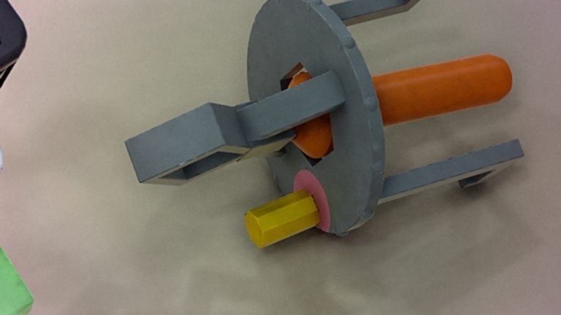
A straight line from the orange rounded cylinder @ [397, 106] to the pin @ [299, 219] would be 0.04 meters long.
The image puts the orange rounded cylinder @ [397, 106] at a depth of 0.51 meters.
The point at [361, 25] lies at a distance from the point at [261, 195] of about 0.07 meters.
